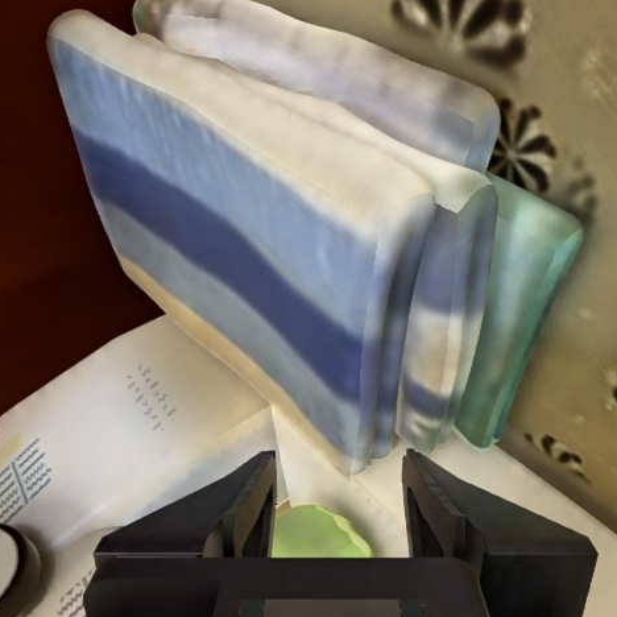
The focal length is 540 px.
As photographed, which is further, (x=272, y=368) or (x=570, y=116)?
(x=272, y=368)

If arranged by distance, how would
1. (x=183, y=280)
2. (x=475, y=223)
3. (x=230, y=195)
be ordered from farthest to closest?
(x=183, y=280) > (x=230, y=195) > (x=475, y=223)

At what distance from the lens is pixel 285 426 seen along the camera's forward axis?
315mm

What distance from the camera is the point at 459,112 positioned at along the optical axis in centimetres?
18.7

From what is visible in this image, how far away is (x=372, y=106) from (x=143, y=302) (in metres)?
0.306

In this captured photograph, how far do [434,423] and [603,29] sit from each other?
0.528 feet

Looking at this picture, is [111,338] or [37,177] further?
[111,338]

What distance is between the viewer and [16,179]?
0.367 metres

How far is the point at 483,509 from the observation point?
0.372 ft

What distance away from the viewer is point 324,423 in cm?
25.7

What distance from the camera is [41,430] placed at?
0.340 meters

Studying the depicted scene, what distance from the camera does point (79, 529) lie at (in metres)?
0.291

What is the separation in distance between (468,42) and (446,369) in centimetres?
12.3

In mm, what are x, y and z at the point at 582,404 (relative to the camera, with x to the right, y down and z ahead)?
(121, 42, 231)

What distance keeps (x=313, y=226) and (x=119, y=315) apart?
31.6cm

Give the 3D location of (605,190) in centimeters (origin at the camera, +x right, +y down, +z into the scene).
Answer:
(10.2, -4.0, 18.3)

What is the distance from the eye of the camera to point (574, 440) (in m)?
0.244
